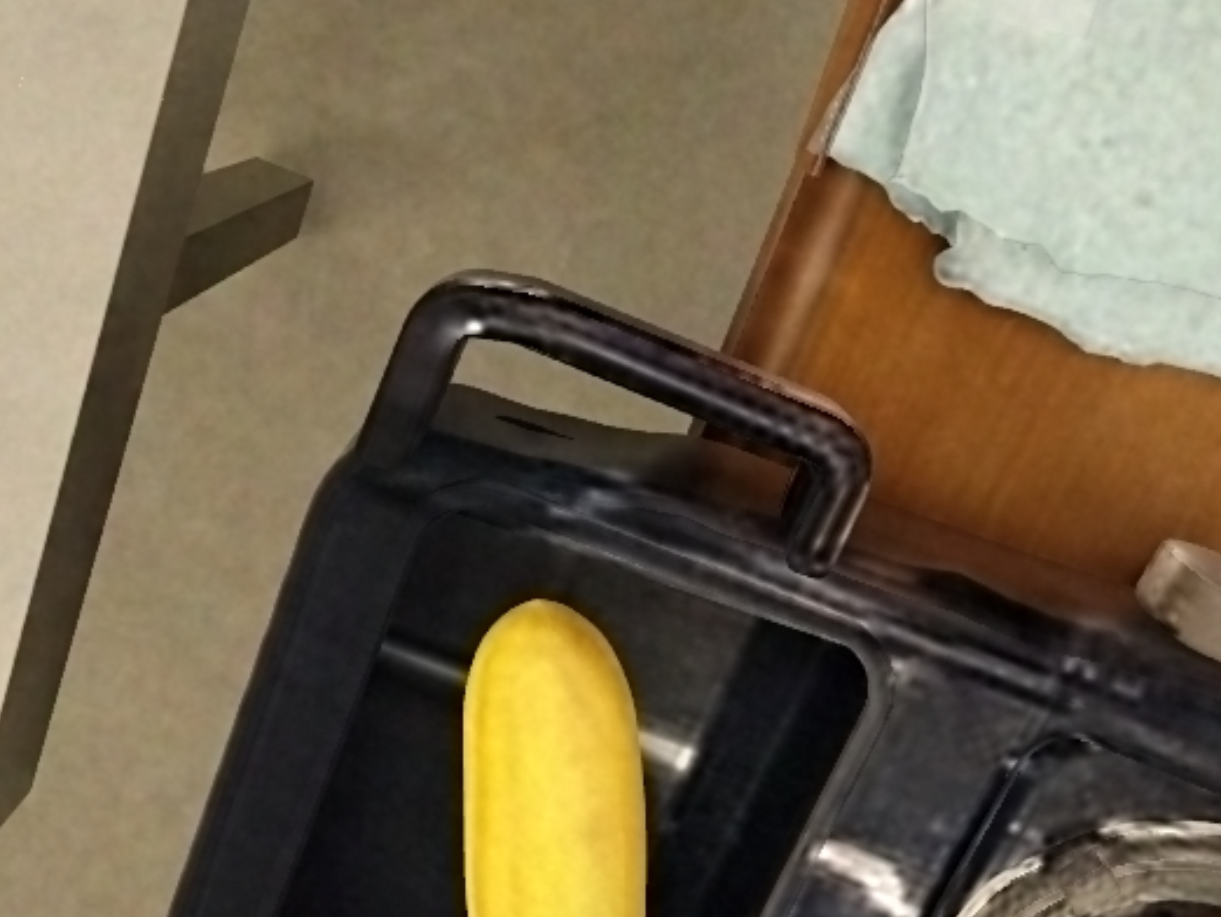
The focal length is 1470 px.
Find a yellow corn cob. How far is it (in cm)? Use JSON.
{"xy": [564, 700], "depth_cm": 24.9}
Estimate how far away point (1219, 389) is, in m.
0.28
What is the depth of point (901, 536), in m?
0.26
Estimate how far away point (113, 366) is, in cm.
28.5
